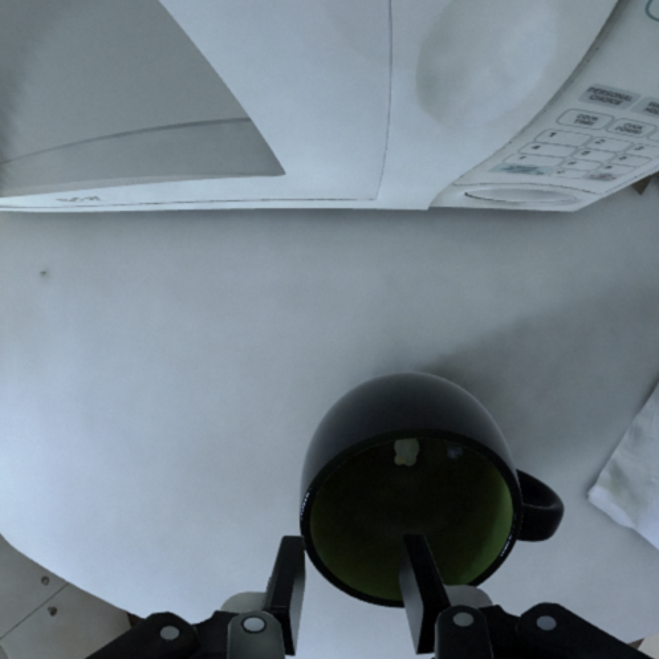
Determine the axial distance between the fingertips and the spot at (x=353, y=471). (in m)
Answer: 0.113 metres
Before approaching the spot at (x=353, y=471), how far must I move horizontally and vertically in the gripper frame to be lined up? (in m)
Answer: right: 0.002 metres; down: 0.023 metres
